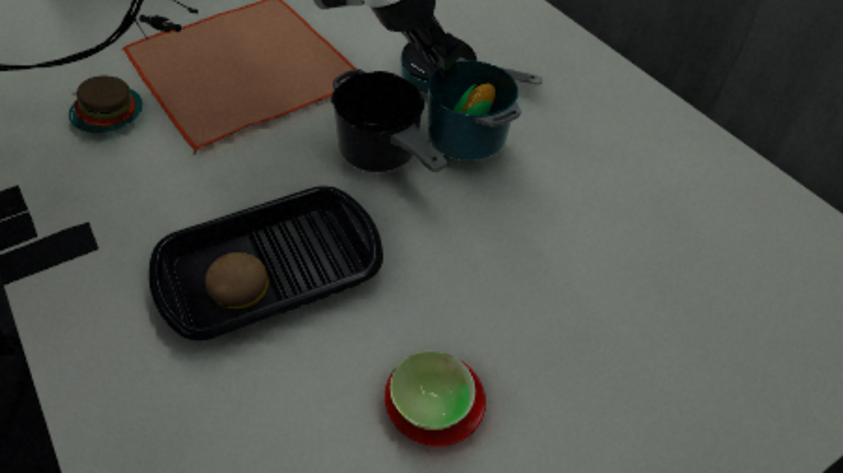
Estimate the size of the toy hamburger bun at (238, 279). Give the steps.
Actual span: about 6.7 cm
Opposite edges: (205, 279), (267, 279)
Span in the image = 267 - 205 = 62 px
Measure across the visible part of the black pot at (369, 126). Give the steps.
Actual span: about 13.5 cm
Opposite edges: (386, 71), (390, 171)
Span in the image = sqrt((390 - 386)^2 + (171 - 71)^2) = 100 px
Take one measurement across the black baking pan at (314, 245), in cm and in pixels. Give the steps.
Actual span: about 25.7 cm
Opposite edges: (153, 298), (375, 224)
Span in the image = sqrt((375 - 153)^2 + (298 - 224)^2) = 234 px
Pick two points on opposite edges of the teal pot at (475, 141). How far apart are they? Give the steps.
Actual span: about 11.5 cm
Opposite edges: (428, 108), (521, 111)
Span in the image = sqrt((521 - 428)^2 + (111 - 108)^2) = 93 px
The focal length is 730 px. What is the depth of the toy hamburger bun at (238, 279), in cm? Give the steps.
Depth = focal length * actual span / span in the image = 730 * 6.7 / 62 = 78.9 cm
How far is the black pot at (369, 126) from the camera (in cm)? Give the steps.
Depth = focal length * actual span / span in the image = 730 * 13.5 / 100 = 98.5 cm
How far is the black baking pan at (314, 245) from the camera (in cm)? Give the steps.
Depth = focal length * actual span / span in the image = 730 * 25.7 / 234 = 80.2 cm
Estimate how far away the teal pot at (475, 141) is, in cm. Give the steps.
Depth = focal length * actual span / span in the image = 730 * 11.5 / 93 = 90.3 cm
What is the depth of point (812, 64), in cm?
97.9
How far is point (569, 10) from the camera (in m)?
1.347
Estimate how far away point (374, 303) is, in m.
0.807
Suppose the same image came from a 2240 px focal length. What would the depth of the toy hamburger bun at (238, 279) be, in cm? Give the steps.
Depth = focal length * actual span / span in the image = 2240 * 6.7 / 62 = 242.1 cm
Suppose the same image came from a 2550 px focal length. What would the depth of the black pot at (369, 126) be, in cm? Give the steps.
Depth = focal length * actual span / span in the image = 2550 * 13.5 / 100 = 344.2 cm
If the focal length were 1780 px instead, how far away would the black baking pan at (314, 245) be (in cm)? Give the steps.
Depth = focal length * actual span / span in the image = 1780 * 25.7 / 234 = 195.5 cm
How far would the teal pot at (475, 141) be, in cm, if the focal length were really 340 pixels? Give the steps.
Depth = focal length * actual span / span in the image = 340 * 11.5 / 93 = 42.0 cm
